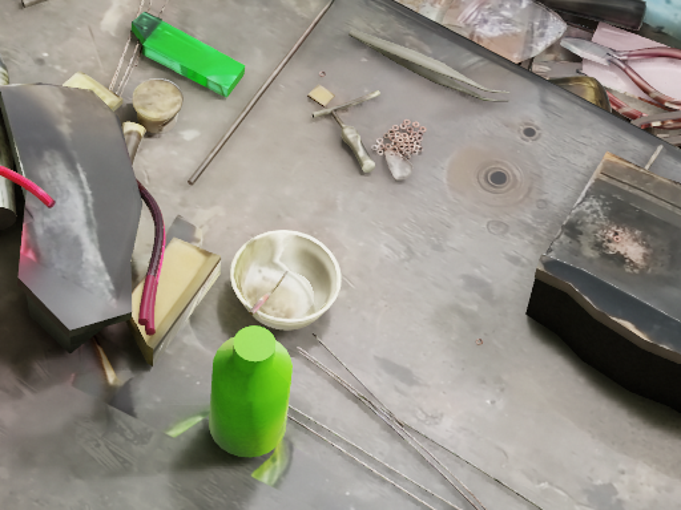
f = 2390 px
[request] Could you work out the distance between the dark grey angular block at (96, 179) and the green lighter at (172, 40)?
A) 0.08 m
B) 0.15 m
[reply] B)
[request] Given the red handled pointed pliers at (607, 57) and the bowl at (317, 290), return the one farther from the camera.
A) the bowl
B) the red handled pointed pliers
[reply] B)
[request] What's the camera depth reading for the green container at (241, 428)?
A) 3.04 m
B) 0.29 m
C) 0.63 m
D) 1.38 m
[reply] D)
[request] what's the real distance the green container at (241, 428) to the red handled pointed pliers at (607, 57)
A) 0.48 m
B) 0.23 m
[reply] A)
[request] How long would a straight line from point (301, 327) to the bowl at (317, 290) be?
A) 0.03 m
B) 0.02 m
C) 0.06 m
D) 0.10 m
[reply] A)
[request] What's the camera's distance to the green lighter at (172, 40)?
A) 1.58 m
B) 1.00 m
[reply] A)
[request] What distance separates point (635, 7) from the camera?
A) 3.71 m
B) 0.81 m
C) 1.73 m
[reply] C)
